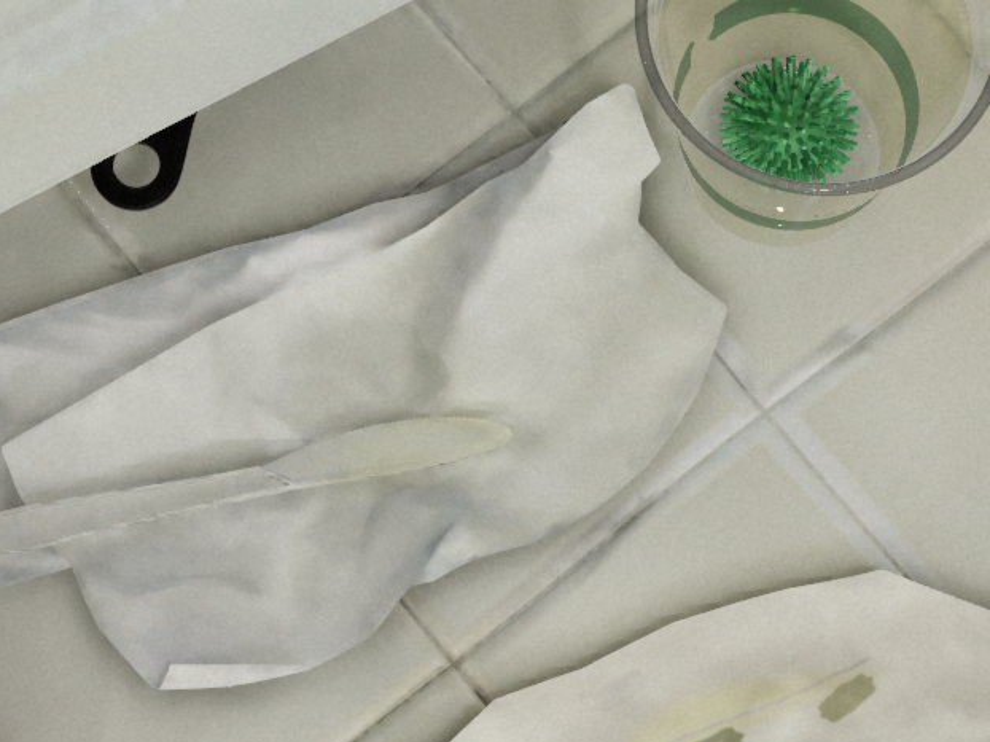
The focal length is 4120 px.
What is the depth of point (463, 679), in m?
1.11
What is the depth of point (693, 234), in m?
1.14
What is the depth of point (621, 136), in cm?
112.0
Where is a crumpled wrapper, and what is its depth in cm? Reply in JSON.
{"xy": [766, 733], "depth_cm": 110.8}
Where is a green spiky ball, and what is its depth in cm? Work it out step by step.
Position in the image: (788, 120)
Edges: (724, 100), (857, 133)
Size in pixels = sqrt((857 - 724)**2 + (133 - 100)**2) = 137 px
Physical size ~ 3.8 cm
Distance from the camera = focal length * physical size / size in pixels = 4120 * 3.8 / 137 = 114.3 cm
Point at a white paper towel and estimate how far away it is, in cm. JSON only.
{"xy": [592, 390], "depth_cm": 112.5}
